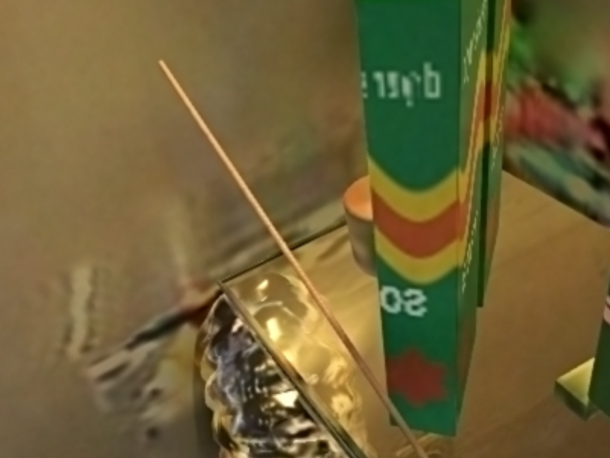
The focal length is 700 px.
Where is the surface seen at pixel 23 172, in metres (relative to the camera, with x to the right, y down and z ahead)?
(-0.149, -0.030, 0.362)

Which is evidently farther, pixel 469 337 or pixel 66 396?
pixel 66 396

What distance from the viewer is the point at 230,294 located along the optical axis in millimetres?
444

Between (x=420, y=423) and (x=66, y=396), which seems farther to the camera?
(x=66, y=396)

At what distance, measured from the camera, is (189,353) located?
48.5 centimetres

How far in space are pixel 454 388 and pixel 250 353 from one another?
153 millimetres

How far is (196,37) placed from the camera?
1.245ft

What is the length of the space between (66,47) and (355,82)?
0.182m

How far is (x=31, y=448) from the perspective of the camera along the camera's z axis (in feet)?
1.481

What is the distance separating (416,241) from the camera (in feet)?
0.902

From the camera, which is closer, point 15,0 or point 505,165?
point 15,0

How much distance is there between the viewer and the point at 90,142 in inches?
14.74

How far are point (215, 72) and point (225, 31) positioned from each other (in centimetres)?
2.3

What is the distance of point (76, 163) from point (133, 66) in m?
0.061

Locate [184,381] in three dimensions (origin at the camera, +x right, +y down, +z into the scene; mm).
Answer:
(-87, 110, 496)

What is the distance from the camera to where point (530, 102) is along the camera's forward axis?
0.466 meters

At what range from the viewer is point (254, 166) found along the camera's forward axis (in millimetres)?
439
